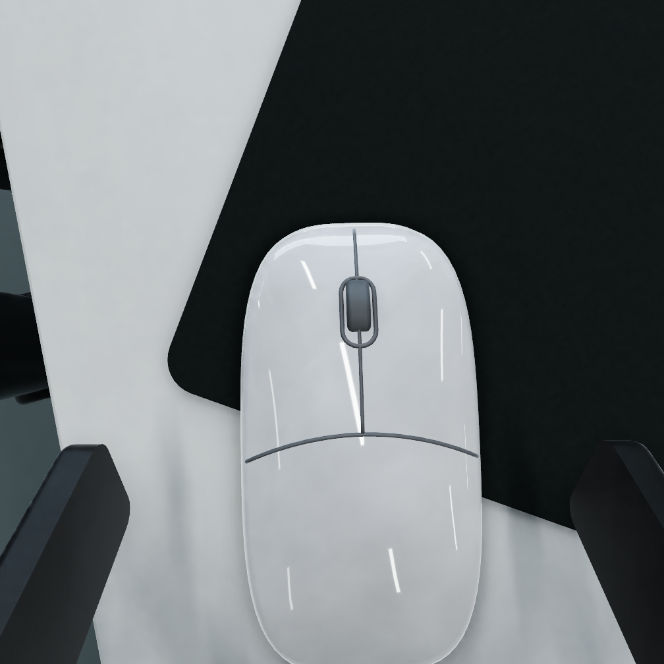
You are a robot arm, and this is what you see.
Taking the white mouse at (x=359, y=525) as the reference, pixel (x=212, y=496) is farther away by 1in.
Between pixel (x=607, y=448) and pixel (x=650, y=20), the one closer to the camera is pixel (x=607, y=448).
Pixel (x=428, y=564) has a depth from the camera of 4in.
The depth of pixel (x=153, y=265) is 5in.
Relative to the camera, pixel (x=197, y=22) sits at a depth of 5in.
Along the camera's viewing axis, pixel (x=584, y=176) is 5in out.
